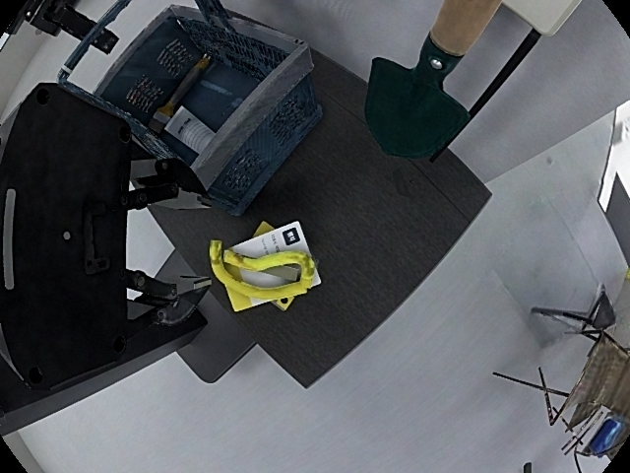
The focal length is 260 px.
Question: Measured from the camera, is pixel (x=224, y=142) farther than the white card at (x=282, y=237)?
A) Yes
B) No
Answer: B

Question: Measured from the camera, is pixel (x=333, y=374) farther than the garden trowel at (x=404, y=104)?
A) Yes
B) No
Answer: A

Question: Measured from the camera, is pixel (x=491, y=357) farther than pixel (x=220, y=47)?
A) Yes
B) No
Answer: A

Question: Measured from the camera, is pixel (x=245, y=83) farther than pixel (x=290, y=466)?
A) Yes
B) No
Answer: B

